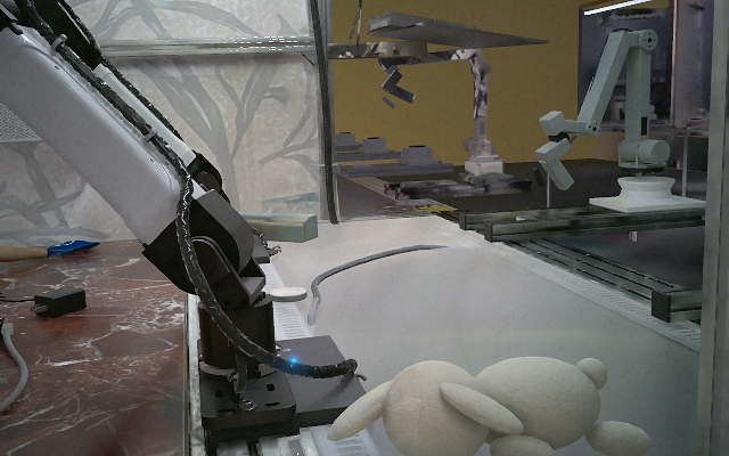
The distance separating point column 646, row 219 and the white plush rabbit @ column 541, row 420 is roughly 931mm.
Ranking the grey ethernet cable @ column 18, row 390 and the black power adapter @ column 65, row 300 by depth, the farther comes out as the black power adapter.
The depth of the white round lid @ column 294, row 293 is 946mm.
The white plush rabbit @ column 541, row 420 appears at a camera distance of 491mm.
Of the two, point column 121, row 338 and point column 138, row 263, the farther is point column 138, row 263.
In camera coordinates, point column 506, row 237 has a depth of 1275mm.
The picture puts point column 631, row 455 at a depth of 500mm.
